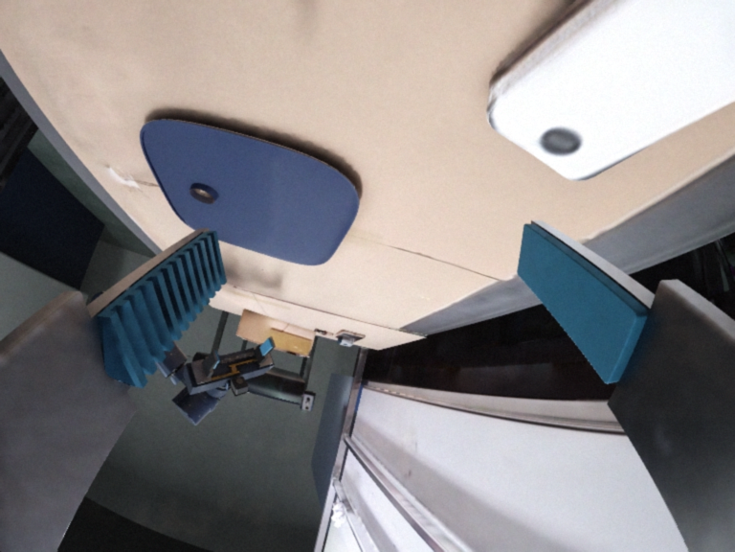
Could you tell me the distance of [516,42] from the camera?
0.349 ft

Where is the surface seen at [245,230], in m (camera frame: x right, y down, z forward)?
(-0.149, -0.055, 0.372)

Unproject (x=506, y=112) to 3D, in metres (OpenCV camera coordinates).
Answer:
(0.061, -0.071, 0.119)

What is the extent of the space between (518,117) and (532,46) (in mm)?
34

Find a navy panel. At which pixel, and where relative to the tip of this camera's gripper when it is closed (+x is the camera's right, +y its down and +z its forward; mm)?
(271, 179), offset (-81, -74, 167)

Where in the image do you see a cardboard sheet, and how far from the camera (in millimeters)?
[236, 296], 855 millimeters

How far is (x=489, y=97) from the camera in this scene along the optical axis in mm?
126

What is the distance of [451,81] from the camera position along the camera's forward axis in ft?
0.456

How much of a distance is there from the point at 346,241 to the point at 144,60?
26.7 cm

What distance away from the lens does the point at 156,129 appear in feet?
0.649

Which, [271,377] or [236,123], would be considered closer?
[236,123]

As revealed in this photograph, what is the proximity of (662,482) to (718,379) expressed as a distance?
0.064ft

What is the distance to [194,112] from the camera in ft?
0.624

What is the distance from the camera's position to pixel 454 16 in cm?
10.4

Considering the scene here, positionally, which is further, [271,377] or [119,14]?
[271,377]

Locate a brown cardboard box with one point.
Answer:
[298,338]

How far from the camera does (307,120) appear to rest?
18.8 cm

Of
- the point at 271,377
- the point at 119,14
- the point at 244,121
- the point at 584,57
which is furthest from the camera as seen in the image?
the point at 271,377

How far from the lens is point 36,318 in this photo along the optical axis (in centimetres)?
3.0

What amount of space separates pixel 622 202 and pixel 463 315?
0.400 metres
